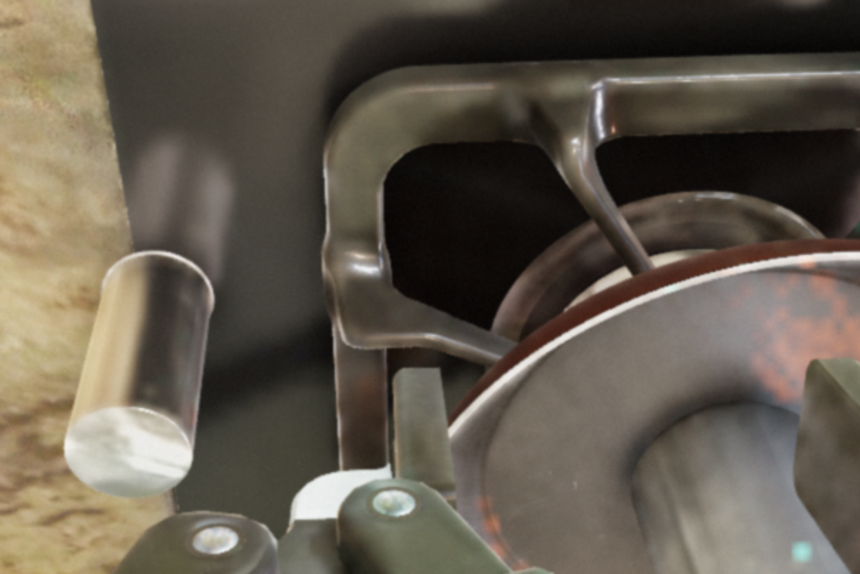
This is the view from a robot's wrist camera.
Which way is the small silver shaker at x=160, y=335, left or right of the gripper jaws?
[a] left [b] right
[a]

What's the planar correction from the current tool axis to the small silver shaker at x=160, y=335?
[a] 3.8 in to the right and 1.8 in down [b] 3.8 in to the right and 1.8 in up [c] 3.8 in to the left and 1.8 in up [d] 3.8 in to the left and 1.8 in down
[d]

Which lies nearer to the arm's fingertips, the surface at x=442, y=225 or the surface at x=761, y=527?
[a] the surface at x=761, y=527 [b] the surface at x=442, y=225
[a]

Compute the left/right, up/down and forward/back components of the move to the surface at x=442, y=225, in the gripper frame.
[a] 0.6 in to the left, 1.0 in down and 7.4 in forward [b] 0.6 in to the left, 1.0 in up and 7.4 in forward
[a]

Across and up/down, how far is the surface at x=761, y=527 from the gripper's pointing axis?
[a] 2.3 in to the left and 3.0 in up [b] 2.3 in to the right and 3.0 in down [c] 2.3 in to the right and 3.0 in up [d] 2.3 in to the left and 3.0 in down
[b]

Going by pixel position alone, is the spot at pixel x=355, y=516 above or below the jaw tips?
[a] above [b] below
[b]

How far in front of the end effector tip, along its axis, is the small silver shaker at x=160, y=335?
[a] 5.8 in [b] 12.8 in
[a]

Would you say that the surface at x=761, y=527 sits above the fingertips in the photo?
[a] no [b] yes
[a]

